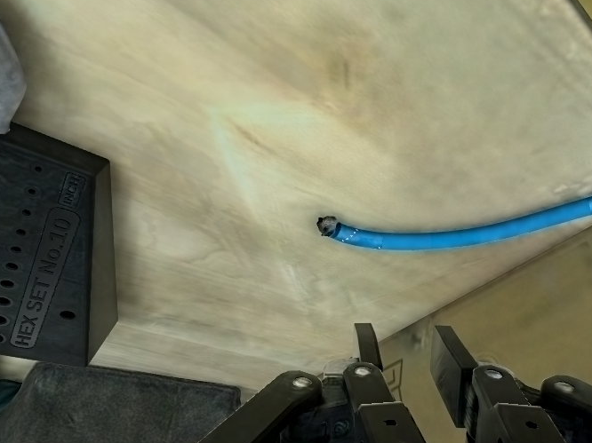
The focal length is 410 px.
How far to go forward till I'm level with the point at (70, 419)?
8.5 in from the fingertips.
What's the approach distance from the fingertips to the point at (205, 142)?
Close to 3.2 in.
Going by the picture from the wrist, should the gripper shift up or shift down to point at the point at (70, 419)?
Go down.
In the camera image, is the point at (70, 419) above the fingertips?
No.
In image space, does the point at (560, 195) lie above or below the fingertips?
In the picture, the point at (560, 195) is above the fingertips.
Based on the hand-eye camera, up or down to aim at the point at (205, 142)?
Camera frame says up.
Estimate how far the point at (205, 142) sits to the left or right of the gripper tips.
Maybe 3.8 in left.
